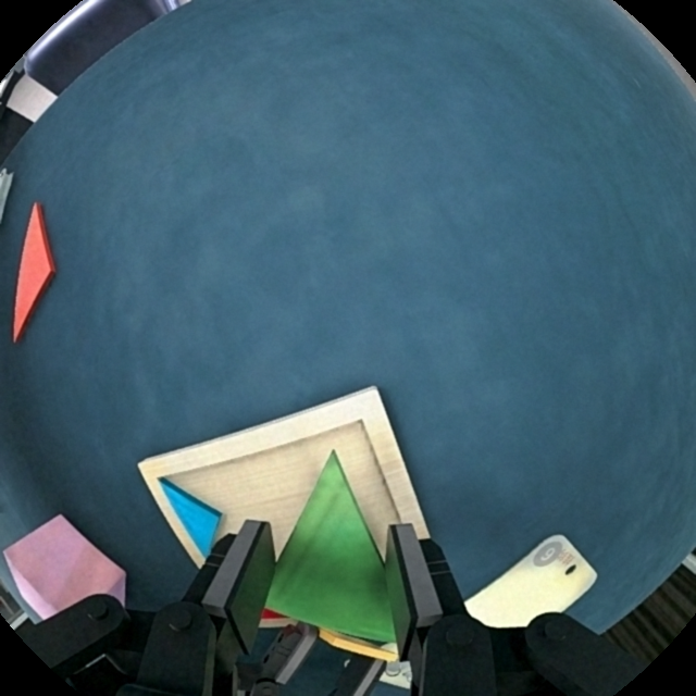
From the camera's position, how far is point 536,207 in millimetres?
108

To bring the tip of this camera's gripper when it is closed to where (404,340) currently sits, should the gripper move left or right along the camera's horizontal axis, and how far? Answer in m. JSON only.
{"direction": "right", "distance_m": 0.027}

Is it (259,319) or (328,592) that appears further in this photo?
(259,319)

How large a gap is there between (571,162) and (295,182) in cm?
14.2

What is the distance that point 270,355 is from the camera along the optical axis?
0.381 ft

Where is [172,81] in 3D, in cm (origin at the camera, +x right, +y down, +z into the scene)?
(-10.7, -16.3, 10.9)

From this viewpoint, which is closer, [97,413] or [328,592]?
[328,592]

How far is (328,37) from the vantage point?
0.346ft

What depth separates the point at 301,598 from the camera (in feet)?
0.253

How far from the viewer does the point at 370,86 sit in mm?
107

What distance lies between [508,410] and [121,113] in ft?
0.909

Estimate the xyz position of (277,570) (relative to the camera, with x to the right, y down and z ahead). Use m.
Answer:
(-0.023, 0.072, 0.077)

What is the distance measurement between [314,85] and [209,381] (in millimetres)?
150

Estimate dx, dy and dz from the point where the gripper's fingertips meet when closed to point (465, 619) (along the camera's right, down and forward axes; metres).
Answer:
(0.028, -0.010, -0.035)

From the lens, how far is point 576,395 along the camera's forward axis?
11.3 centimetres

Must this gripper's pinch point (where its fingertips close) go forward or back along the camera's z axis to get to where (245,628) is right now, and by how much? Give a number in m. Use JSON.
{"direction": "back", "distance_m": 0.028}

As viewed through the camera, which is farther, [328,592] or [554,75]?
[554,75]

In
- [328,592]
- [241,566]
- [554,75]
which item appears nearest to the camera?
[241,566]

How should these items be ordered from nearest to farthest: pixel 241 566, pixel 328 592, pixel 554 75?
1. pixel 241 566
2. pixel 328 592
3. pixel 554 75

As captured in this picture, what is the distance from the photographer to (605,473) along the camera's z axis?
0.114m

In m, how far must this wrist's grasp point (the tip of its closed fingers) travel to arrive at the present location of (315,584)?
0.017

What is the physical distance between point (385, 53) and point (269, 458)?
0.209 meters

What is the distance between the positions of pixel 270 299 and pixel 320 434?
0.185ft

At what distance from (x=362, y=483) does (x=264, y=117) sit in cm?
17.0

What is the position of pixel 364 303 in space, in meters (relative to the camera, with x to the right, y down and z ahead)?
(0.006, -0.017, 0.114)

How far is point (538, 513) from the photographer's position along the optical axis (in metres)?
0.116

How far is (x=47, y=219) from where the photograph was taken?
11.7 centimetres
